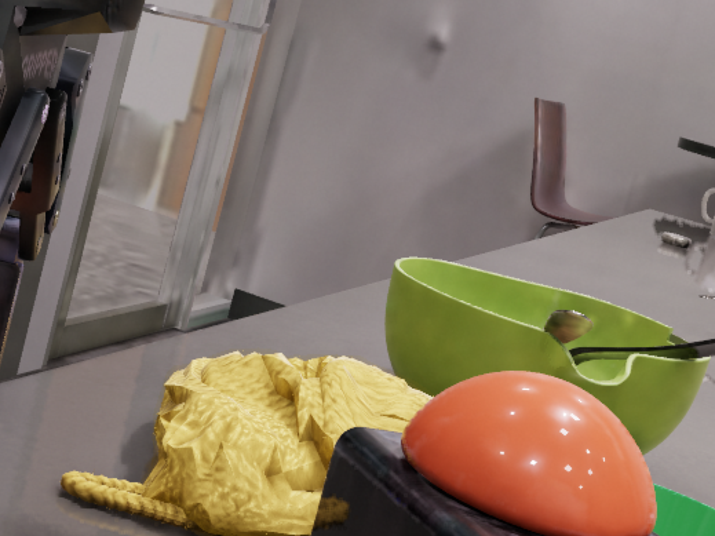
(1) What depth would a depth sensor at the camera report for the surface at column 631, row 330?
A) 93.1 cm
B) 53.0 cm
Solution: A
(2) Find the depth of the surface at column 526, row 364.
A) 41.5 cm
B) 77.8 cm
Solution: B
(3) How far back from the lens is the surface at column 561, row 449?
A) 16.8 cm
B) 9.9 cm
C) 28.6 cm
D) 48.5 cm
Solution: D
